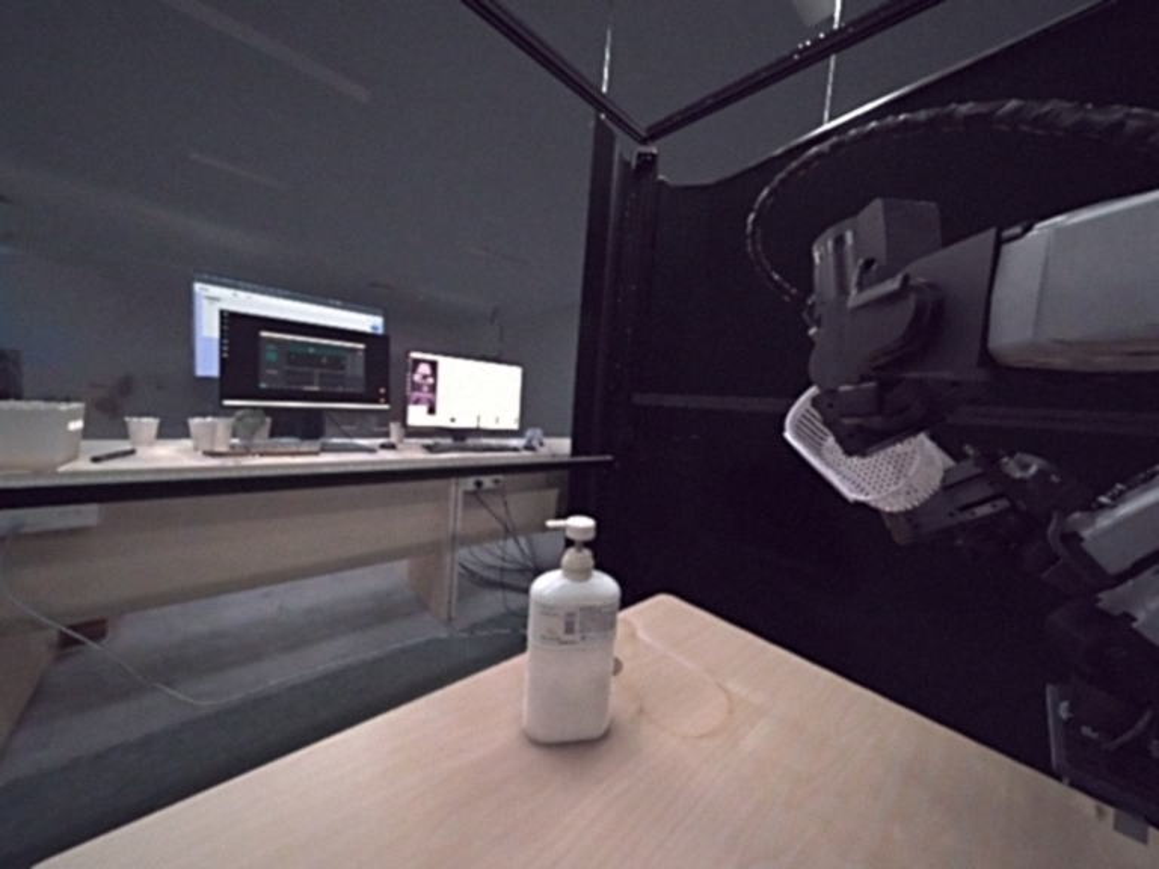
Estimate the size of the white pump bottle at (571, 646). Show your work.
Physical size ≈ 17.6 cm
Opposite edges: (566, 740), (575, 582)
Size in pixels = √((575 - 566)² + (740 - 582)²) = 158 px
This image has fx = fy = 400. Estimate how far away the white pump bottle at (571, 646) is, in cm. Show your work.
Depth = focal length · physical size / size in pixels = 400 · 17.6 / 158 = 44.6 cm
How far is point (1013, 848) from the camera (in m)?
0.364
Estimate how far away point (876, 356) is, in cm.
21.2
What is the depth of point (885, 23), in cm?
105.7
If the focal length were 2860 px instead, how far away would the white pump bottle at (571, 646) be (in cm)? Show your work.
Depth = focal length · physical size / size in pixels = 2860 · 17.6 / 158 = 318.6 cm
